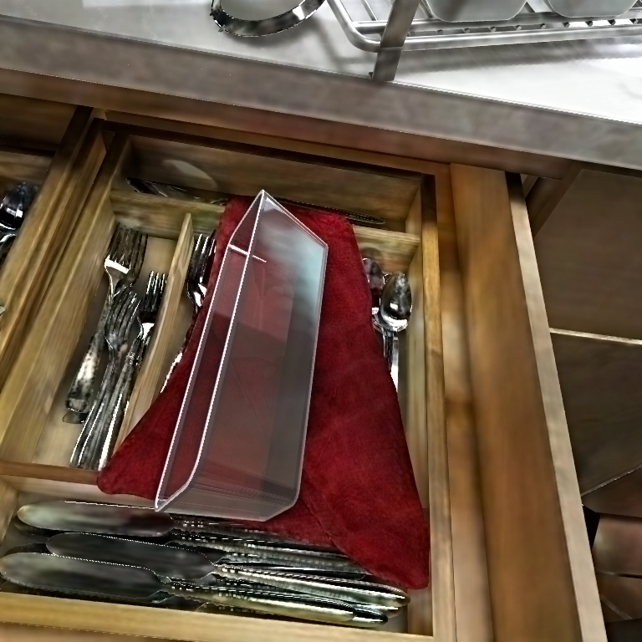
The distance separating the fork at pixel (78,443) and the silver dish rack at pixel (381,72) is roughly 31.6 centimeters.
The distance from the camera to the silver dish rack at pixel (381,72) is 33.0 centimeters.
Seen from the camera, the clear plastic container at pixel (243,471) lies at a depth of 27.4 centimeters.
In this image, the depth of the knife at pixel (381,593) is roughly 33.7 centimeters.
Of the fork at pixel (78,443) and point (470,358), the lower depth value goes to the fork at pixel (78,443).
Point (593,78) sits 37.2 centimeters from the camera.
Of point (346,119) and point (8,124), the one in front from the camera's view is point (346,119).
